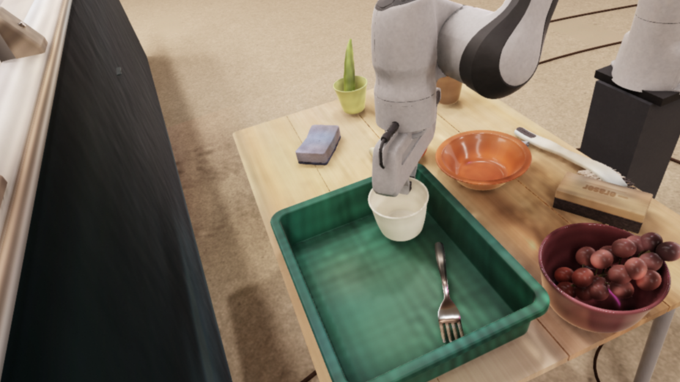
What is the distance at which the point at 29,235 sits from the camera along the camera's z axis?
0.40 metres

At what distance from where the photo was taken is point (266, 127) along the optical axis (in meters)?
1.07

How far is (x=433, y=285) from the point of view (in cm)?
63.3

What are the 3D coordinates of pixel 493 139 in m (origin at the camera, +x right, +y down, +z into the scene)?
(0.290, -0.097, 0.823)

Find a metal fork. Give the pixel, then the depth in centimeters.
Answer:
[450,315], 58.8 centimeters

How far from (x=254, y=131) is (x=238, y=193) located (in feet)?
2.04

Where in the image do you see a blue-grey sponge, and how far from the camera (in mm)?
[327, 142], 920 mm

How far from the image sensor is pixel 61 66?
2.484ft

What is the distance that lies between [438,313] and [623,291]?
0.728 ft

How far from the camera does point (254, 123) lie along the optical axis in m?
2.03

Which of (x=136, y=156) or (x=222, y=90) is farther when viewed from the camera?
(x=222, y=90)

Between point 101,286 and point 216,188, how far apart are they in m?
1.19

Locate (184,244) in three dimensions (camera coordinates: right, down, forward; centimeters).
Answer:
(-42.6, 14.6, 122.0)

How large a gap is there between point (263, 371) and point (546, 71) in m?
1.75

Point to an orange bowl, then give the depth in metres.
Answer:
(481, 167), 0.822 metres

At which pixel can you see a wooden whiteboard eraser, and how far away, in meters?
(616, 202), 0.651 meters

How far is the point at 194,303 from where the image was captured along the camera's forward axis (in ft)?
3.33

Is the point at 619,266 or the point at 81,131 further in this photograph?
the point at 81,131

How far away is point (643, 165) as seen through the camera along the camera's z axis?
3.343 ft

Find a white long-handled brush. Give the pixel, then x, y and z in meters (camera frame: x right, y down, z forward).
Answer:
[594, 173], at (0.425, -0.030, 0.726)

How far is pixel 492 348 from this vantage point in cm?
53.9

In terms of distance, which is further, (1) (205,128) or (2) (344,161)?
(1) (205,128)
